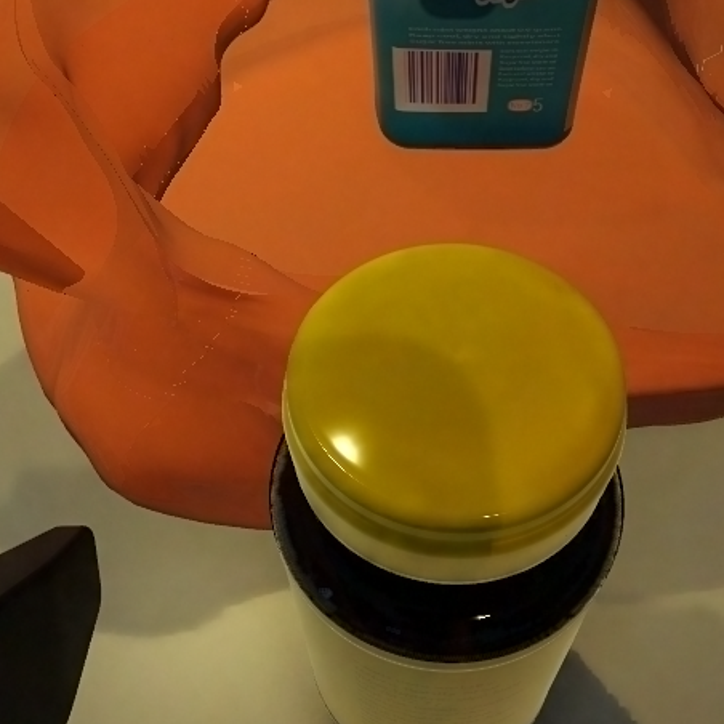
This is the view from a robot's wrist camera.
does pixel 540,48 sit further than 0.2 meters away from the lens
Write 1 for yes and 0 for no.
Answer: 1
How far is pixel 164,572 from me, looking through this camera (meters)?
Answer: around 0.213 meters
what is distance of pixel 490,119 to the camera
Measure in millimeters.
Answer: around 263 millimeters
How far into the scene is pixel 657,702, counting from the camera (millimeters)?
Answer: around 194 millimeters
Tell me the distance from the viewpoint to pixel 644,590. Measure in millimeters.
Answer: around 207 millimeters
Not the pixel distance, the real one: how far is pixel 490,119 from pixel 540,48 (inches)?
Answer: around 1.0 inches
